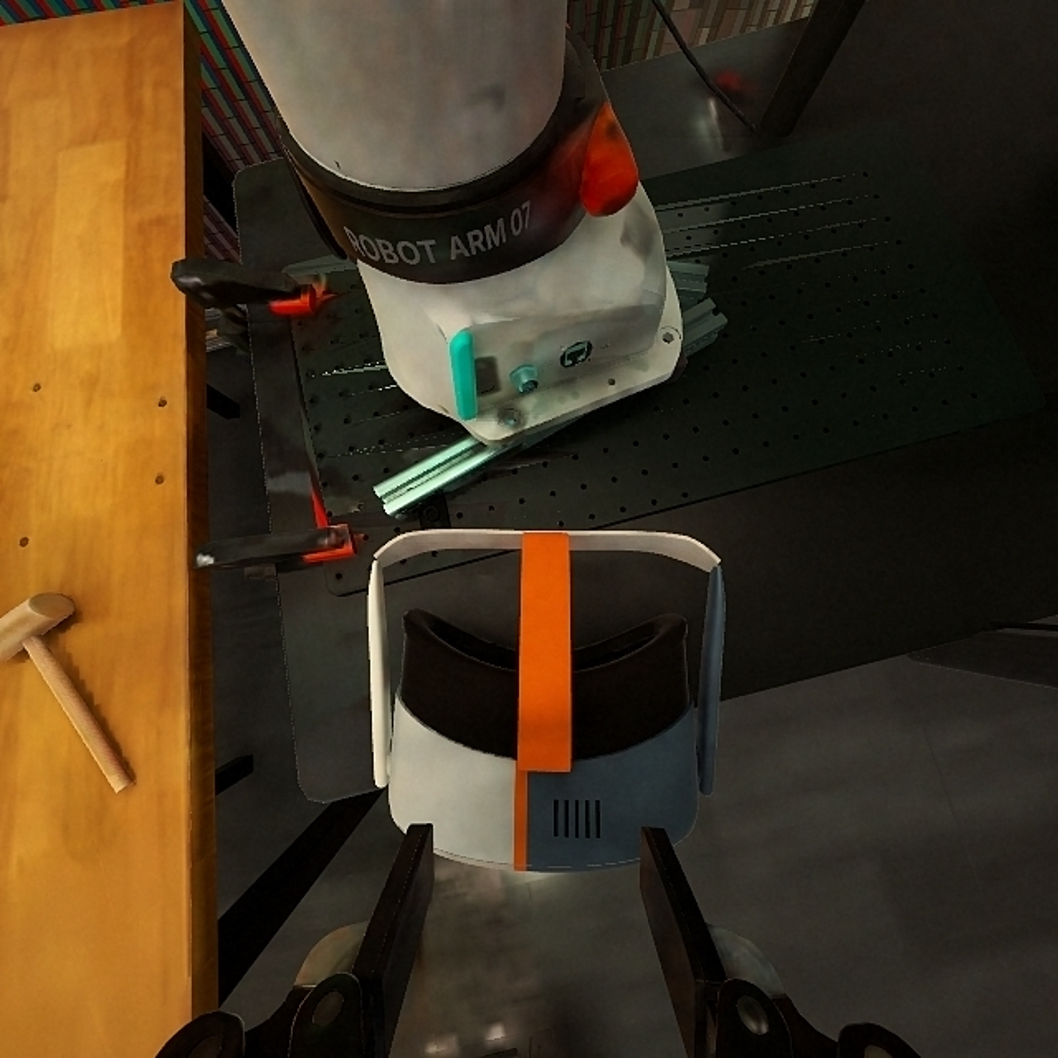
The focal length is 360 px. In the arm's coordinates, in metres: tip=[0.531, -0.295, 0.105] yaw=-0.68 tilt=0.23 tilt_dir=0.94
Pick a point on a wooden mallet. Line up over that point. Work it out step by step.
Wooden mallet: at (38, 614)
Where the gripper would land: (535, 761)
Gap right in the image ~ -0.408 m
Gap up in the image ~ 0.062 m
Image right, in the arm's axes = (cos(yaw), sin(yaw)) = (cos(-0.68), sin(-0.68)) = (0.778, -0.629)
Image up, in the arm's axes = (-sin(yaw), cos(yaw)) = (0.629, 0.778)
Move = gap right * image right + gap up * image up = -0.408 * (0.778, -0.629) + 0.062 * (0.629, 0.778) = (-0.278, 0.305) m
Target = tip + move = (0.531, -0.295) + (-0.278, 0.305) = (0.253, 0.010) m
Length of the move = sqrt((-0.278)**2 + 0.305**2) = 0.413 m
Lined up to begin with (within 0.02 m)? 0.413 >= 0.02, so no
